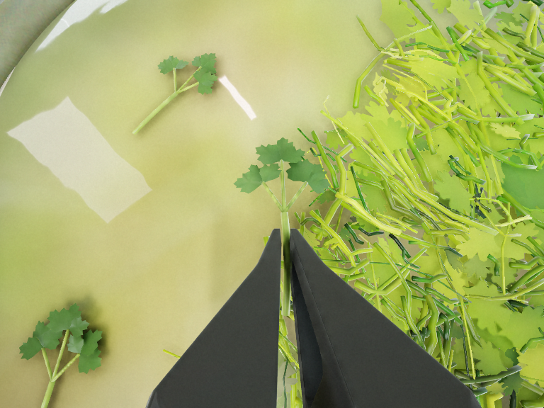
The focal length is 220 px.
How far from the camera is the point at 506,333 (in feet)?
0.459

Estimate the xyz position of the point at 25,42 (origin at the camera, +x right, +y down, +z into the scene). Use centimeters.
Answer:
(-22.1, -14.4, 19.2)

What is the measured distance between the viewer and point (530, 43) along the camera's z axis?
0.193 meters

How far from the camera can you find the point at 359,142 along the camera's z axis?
16.9cm

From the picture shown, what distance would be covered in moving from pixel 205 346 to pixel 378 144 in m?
0.176

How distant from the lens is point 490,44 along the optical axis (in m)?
0.190

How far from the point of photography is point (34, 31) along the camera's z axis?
19.5cm

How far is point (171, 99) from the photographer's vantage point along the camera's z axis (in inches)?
7.01

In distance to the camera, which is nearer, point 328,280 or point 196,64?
point 328,280

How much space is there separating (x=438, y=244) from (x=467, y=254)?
0.018 meters

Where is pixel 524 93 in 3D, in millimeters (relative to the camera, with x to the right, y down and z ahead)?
(213, -94, 182)

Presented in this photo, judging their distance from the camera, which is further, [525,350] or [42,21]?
[42,21]

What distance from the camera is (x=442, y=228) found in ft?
0.513

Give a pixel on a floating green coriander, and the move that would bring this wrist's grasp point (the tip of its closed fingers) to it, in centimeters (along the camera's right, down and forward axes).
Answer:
[528, 11], offset (23.3, -19.6, 9.4)

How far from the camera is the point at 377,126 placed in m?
0.172

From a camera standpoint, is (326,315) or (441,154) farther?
(441,154)

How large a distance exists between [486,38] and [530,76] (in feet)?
0.163

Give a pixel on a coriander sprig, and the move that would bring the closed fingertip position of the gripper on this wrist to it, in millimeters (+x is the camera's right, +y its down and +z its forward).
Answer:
[88,342], offset (-124, 73, 33)

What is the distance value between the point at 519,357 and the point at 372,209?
0.422ft

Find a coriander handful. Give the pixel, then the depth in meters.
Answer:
(472,90), 0.179 meters
